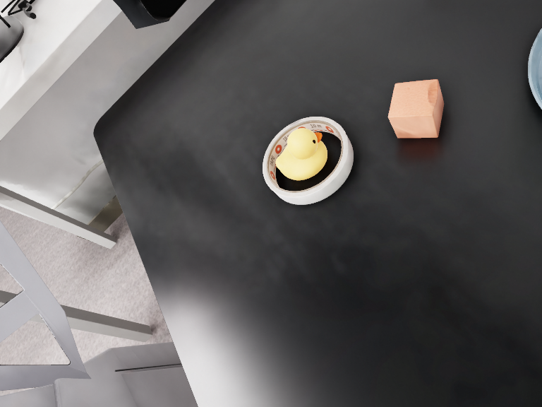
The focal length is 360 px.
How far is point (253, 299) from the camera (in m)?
0.330
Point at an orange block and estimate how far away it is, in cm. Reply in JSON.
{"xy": [423, 111], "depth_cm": 28.8}
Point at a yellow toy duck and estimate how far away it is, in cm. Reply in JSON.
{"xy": [300, 160], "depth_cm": 34.1}
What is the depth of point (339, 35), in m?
0.417
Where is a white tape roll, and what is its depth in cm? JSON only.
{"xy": [308, 196], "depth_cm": 32.9}
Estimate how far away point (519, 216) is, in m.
0.255
